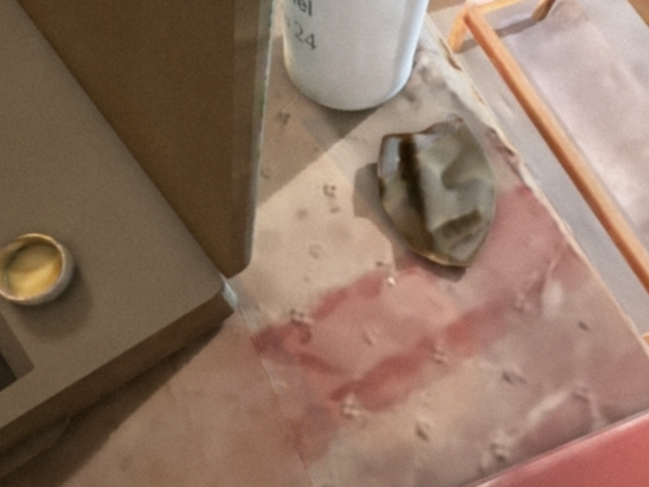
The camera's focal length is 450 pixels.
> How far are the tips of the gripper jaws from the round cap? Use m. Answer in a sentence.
Distance from the claw tips to the round cap is estimated at 0.227 metres.
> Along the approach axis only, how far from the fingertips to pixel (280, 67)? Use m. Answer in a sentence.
Measured along the approach axis, the fingertips are short of pixel (280, 67) by 0.348 metres.
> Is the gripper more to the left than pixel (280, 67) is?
No.
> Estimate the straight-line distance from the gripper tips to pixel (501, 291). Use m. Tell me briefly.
Distance from the fingertips to pixel (501, 291): 0.255 metres.
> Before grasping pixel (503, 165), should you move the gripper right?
Yes.
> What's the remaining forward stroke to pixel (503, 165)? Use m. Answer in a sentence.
For the fingertips to be even with pixel (503, 165), the arm must advance 0.284 metres.
